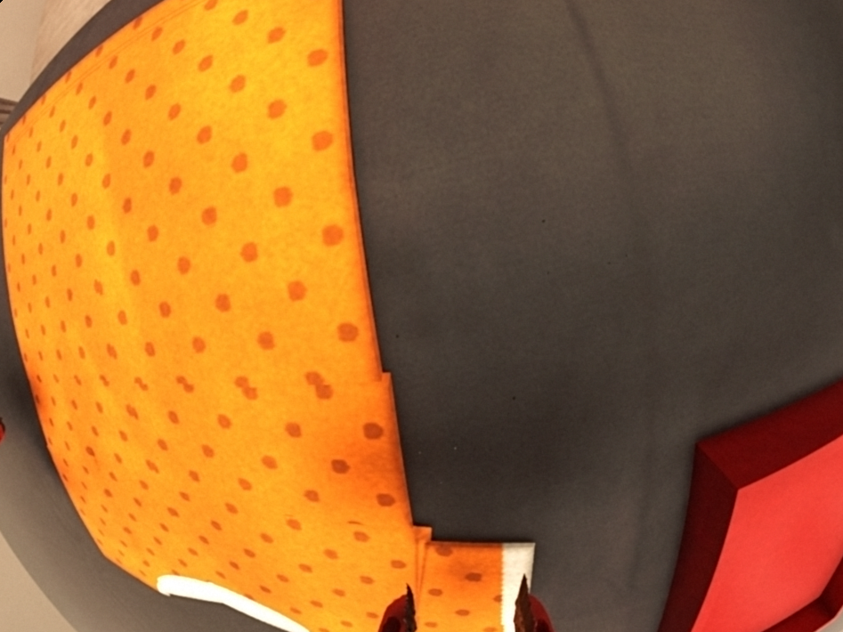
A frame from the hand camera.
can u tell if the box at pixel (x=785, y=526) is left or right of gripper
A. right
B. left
A.
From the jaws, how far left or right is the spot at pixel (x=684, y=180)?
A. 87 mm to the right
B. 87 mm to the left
A.
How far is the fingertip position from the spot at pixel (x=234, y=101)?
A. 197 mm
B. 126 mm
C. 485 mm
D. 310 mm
A.
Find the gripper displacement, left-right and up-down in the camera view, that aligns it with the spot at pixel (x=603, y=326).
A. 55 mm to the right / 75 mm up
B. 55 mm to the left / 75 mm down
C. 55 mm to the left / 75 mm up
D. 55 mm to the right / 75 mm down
A.
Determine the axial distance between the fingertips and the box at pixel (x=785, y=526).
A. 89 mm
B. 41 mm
B.
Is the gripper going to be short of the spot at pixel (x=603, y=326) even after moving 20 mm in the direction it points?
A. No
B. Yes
B.
